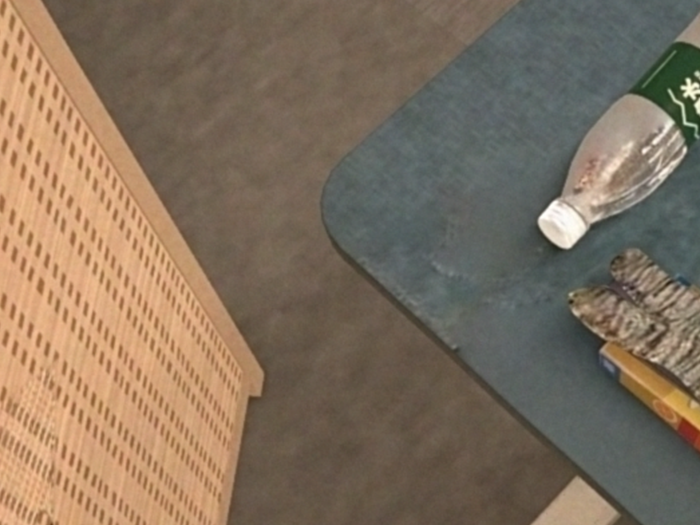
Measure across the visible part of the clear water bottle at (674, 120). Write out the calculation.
Physical size: about 6.3 cm
Edges: (634, 84), (697, 141)
Size in the image = sqrt((697 - 634)^2 + (141 - 84)^2) = 85 px
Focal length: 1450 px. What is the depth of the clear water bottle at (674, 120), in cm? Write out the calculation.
Depth = focal length * physical size / size in the image = 1450 * 6.3 / 85 = 107.5 cm
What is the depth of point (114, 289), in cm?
137.3
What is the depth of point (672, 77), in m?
1.052
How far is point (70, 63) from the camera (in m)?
1.237
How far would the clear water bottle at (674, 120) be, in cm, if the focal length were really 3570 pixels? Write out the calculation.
Depth = focal length * physical size / size in the image = 3570 * 6.3 / 85 = 264.6 cm
